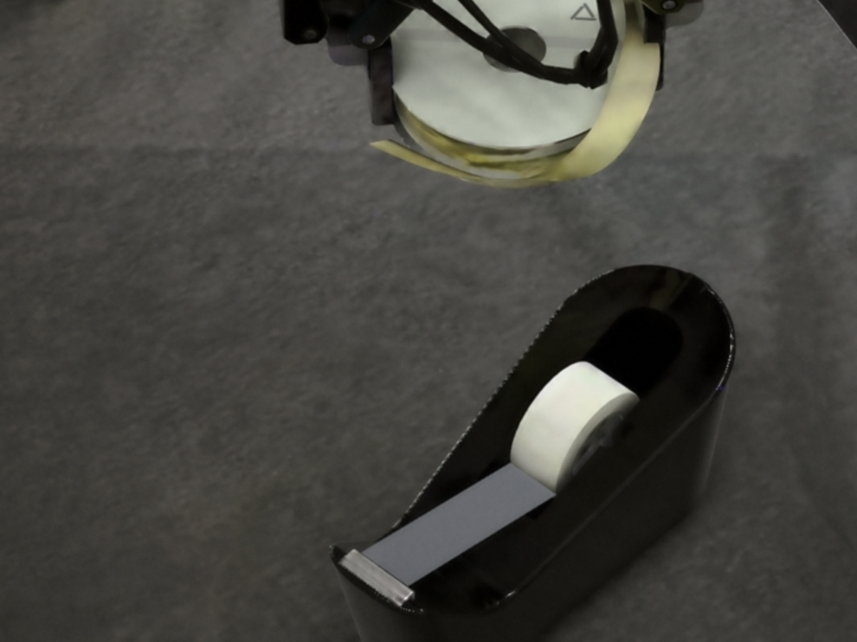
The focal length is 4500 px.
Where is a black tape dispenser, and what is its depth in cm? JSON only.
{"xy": [548, 483], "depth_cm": 141.1}
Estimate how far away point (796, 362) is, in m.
1.502
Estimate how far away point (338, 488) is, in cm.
146.5
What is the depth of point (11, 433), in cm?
147.8
